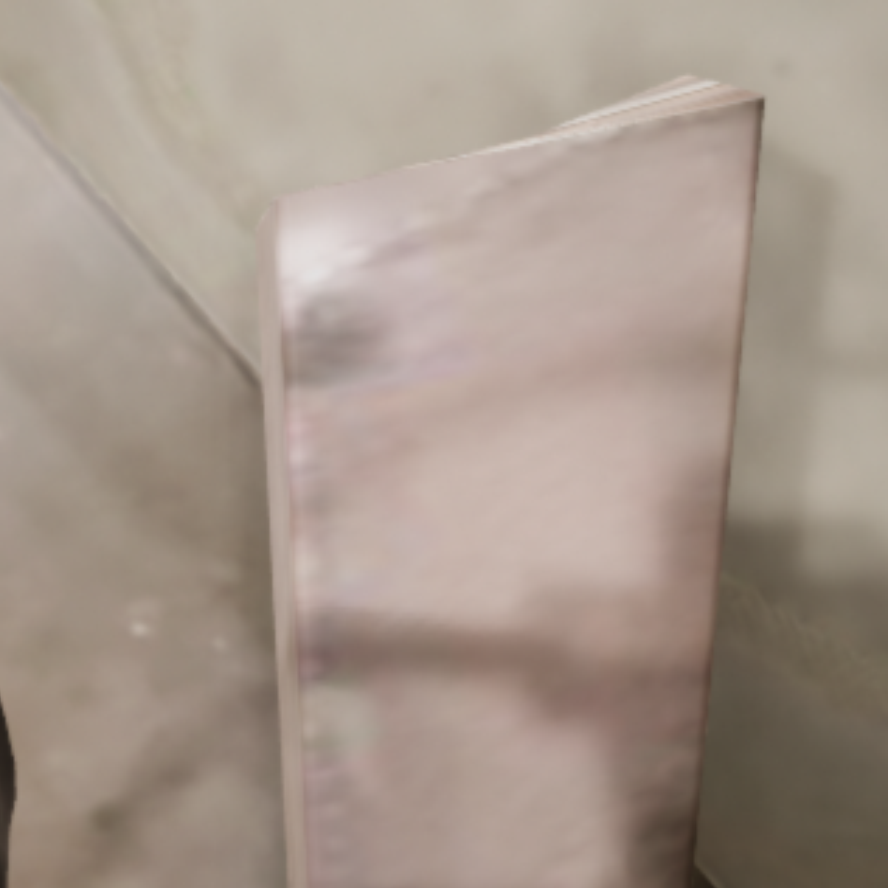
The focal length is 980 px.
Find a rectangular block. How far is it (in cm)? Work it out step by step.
Position in the image: (557, 456)
Edge pixels: (272, 562), (721, 562)
Size in pixels = 721 - 272 = 449 px
Actual size ≈ 6.3 cm
Depth = focal length × actual size / size in pixels = 980 × 6.3 / 449 = 13.8 cm
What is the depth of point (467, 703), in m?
0.130
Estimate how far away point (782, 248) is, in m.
0.191
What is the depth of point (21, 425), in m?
0.194
